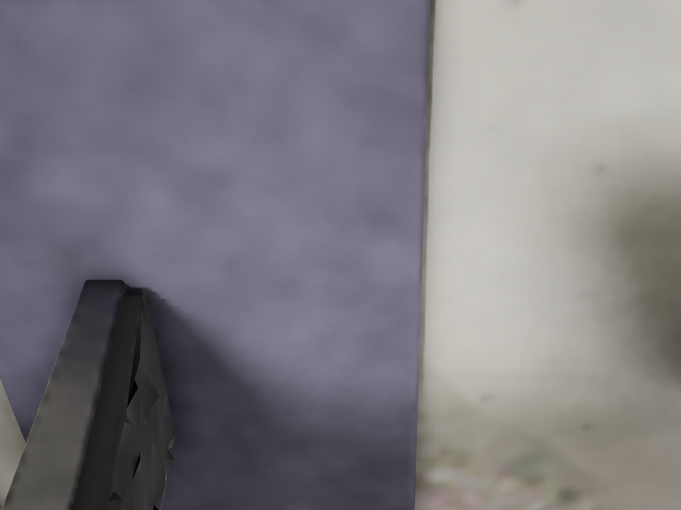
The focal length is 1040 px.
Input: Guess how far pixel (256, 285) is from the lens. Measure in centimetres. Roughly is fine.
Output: 11 centimetres.
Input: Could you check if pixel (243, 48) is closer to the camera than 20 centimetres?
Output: Yes.
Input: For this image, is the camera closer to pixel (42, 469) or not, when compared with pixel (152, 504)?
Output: Yes.
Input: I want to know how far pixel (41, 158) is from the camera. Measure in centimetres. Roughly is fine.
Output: 10 centimetres.
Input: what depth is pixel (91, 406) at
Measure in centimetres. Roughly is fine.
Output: 9 centimetres.
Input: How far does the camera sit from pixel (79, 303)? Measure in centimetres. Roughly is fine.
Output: 10 centimetres.
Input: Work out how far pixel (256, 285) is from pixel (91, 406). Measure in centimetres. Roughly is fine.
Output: 2 centimetres.
